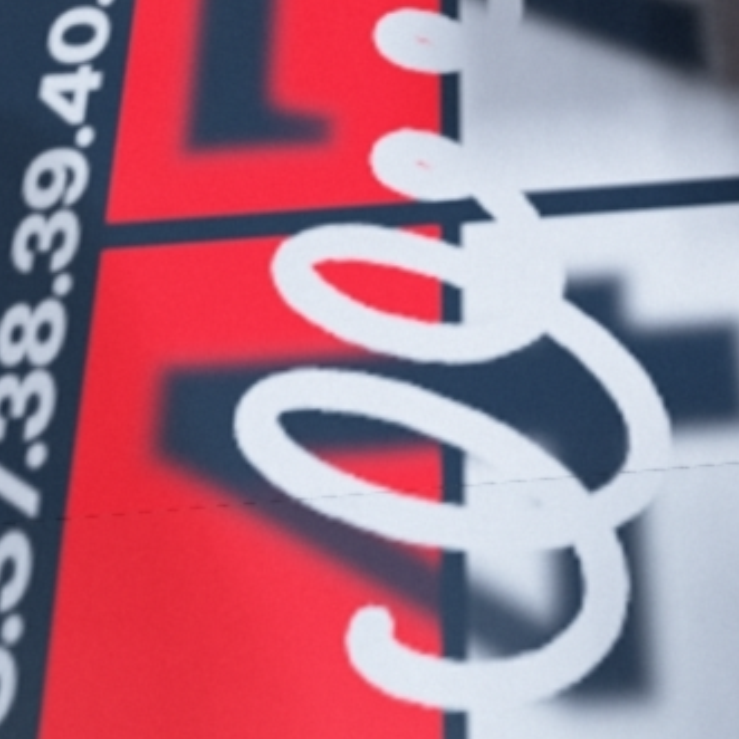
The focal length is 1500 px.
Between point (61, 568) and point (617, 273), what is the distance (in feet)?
0.13

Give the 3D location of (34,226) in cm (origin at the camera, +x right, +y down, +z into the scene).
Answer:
(-2.2, -1.0, 10.1)

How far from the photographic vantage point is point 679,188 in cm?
9.9

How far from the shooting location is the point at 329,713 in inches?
3.35

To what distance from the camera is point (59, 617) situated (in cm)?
8.9

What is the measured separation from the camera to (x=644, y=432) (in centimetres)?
9.1

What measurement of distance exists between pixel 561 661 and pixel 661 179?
3.4 cm

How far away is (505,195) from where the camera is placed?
3.94 inches

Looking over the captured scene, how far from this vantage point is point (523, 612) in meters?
0.09

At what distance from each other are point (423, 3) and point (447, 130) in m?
0.01

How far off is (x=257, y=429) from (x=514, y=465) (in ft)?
0.05

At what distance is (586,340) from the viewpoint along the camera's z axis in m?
0.09

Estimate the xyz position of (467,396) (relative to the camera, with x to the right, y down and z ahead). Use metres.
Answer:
(0.006, 0.002, 0.093)

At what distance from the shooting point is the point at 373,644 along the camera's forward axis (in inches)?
3.41

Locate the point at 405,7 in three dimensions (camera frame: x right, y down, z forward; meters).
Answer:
(0.003, -0.026, 0.108)

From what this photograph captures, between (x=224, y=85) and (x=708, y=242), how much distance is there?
0.04 m

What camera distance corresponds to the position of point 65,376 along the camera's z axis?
0.314 ft
